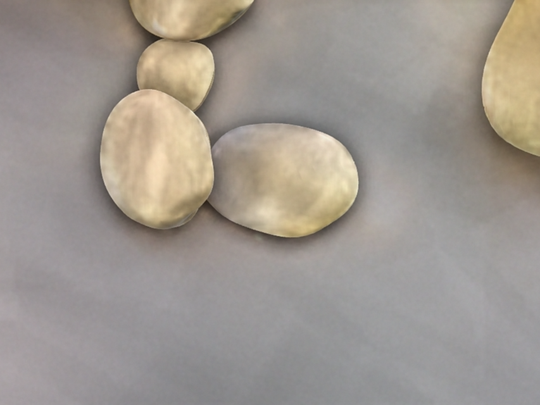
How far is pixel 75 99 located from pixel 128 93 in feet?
0.04

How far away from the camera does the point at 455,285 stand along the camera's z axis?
0.33 meters

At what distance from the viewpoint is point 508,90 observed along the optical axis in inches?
12.10

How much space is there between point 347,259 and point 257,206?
2.6cm

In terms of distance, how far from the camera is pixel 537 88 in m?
0.30

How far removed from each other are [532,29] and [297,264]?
79 mm

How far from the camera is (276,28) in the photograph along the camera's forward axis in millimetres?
346

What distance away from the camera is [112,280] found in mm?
338

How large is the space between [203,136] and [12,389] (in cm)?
7.7

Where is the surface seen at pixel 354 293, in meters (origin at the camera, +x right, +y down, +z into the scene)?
(0.020, 0.022, 0.334)

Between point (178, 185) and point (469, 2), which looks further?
point (469, 2)

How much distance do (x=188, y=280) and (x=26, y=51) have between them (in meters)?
0.07

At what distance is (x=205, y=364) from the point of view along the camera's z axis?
13.15 inches

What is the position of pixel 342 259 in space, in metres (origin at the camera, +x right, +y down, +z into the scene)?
(0.017, 0.014, 0.336)

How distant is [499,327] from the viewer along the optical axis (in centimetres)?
33.1

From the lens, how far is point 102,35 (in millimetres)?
348

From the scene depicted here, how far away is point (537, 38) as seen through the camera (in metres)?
0.31

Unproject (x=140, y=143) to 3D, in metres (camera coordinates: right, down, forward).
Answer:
(-0.030, -0.014, 0.321)
